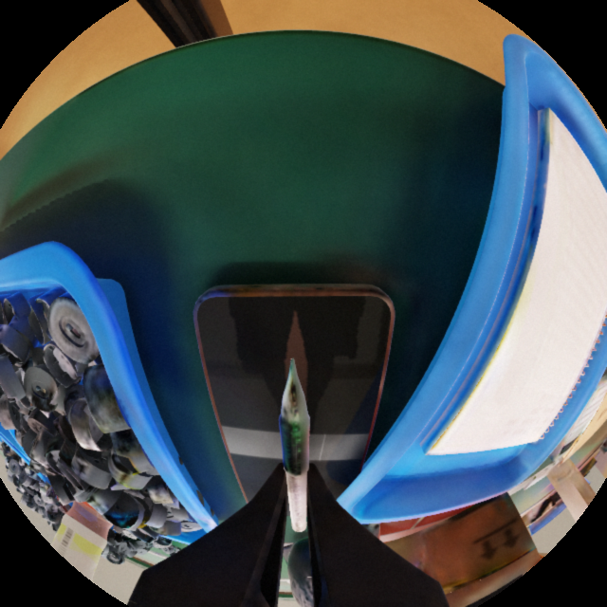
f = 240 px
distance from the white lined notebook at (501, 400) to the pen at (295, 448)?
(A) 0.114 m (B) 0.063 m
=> (A) 0.114 m
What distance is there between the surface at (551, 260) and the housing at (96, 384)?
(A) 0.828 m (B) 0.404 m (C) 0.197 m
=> (C) 0.197 m
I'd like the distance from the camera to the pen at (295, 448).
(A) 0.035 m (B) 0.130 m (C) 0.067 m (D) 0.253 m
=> (C) 0.067 m
